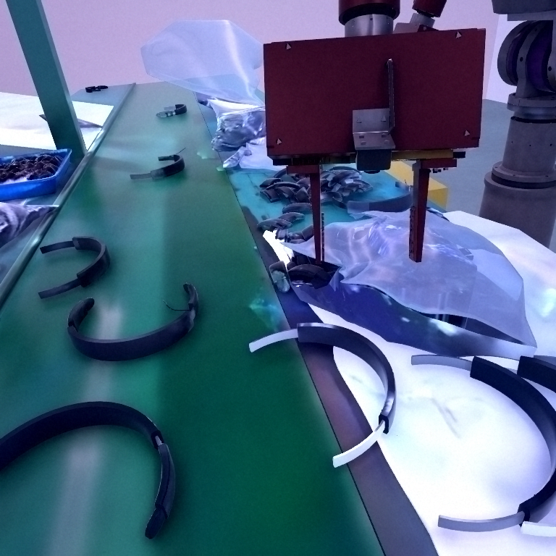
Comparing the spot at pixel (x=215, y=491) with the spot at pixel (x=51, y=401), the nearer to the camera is the spot at pixel (x=215, y=491).
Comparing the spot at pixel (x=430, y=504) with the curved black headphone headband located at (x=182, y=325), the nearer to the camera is the spot at pixel (x=430, y=504).
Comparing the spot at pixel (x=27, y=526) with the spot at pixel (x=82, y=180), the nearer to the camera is the spot at pixel (x=27, y=526).
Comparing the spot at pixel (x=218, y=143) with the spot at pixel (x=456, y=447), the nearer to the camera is the spot at pixel (x=456, y=447).
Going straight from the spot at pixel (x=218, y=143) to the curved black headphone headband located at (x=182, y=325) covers 33.3 in.
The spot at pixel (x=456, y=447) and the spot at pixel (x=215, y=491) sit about 8.4 in from each other.
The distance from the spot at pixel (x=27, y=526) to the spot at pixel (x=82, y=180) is 40.1 in.
